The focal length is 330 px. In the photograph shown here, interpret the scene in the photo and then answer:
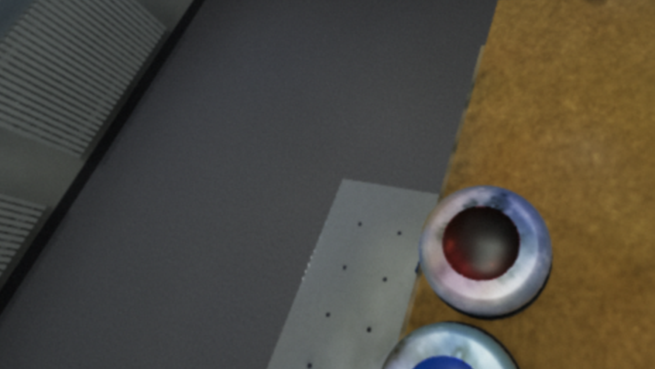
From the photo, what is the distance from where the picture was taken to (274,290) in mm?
1737

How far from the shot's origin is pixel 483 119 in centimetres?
21.4

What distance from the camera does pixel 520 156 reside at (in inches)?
7.47

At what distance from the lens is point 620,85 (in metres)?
0.172

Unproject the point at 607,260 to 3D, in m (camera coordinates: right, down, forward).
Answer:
(0.151, 0.041, 0.141)

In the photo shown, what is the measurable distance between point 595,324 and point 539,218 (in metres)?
0.064

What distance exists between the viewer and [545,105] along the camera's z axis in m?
0.194

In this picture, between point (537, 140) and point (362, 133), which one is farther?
point (362, 133)

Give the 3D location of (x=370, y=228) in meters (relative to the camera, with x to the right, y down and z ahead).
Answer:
(0.104, 0.095, 0.695)

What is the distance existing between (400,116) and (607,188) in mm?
1704

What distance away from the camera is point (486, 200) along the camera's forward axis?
15.5 centimetres

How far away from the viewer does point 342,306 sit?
2.152 ft

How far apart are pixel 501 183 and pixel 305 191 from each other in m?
1.729

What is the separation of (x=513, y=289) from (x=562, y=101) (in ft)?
0.459

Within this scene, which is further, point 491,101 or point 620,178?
point 491,101

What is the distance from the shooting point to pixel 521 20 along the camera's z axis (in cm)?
23.1

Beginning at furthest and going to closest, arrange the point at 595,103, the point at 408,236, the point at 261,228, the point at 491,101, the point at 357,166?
the point at 261,228 > the point at 357,166 > the point at 408,236 > the point at 491,101 > the point at 595,103

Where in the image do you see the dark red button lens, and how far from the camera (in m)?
(483, 233), 0.146 m
